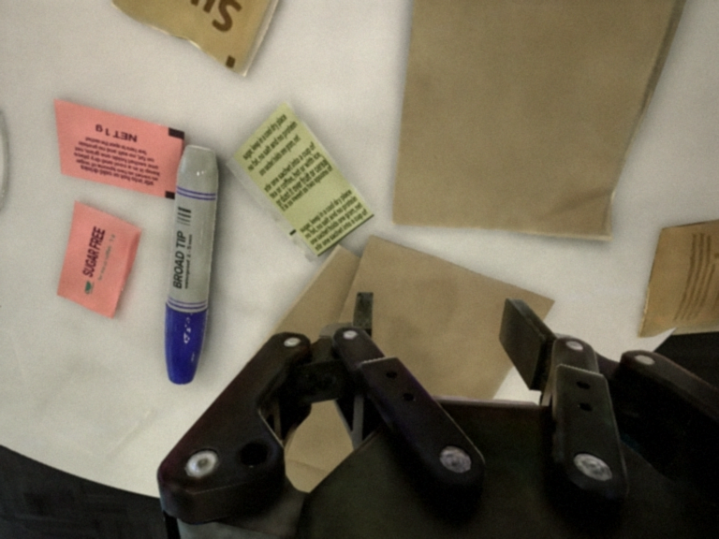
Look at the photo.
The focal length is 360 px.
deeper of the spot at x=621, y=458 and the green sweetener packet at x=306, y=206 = the green sweetener packet at x=306, y=206
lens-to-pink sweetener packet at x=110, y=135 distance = 178 mm
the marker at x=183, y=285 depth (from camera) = 187 mm
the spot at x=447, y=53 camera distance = 158 mm
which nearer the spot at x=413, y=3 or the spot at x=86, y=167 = the spot at x=413, y=3
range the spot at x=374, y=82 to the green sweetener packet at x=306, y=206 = 67 mm
